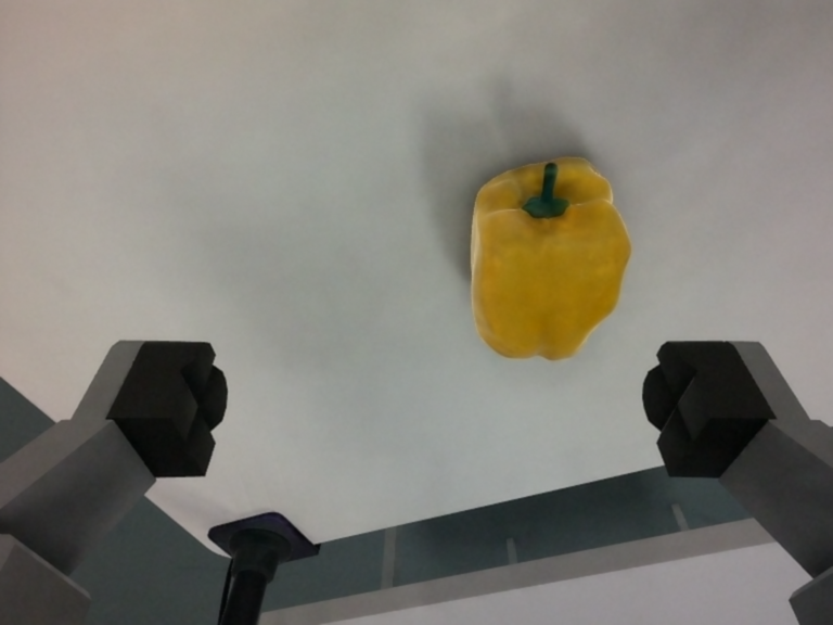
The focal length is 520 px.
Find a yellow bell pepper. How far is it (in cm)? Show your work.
Position in the image: (571, 237)
Edges: (470, 259), (628, 259)
Span in pixels = 628 − 470 = 158 px
Real span ≈ 6.5 cm
Depth = focal length × real span ÷ span in pixels = 520 × 6.5 ÷ 158 = 21.4 cm
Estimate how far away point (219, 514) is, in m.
0.43
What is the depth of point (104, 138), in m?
0.25
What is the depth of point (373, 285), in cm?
29.7
